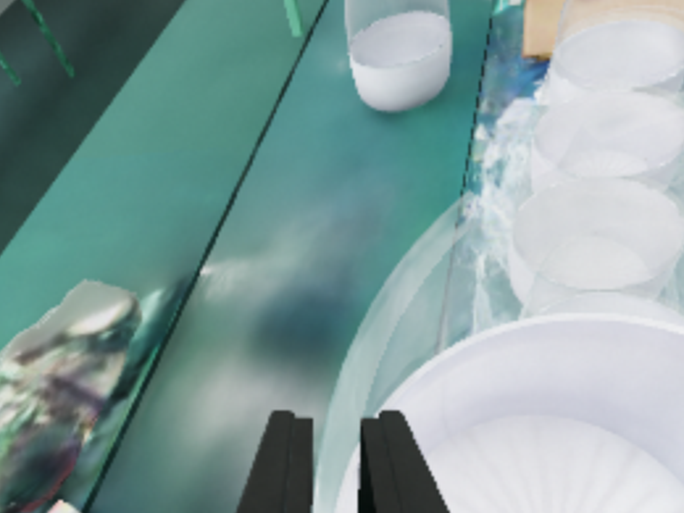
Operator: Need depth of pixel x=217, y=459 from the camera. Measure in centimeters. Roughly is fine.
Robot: ~55 centimeters
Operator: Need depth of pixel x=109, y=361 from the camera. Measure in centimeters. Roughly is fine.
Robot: ~65 centimeters
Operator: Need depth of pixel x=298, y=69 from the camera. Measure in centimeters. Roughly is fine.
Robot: ~114 centimeters
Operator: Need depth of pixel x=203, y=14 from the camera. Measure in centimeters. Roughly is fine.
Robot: ~142 centimeters
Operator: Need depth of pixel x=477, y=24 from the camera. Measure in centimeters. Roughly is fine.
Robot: ~110 centimeters
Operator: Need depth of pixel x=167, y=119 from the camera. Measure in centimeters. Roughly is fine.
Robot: ~111 centimeters
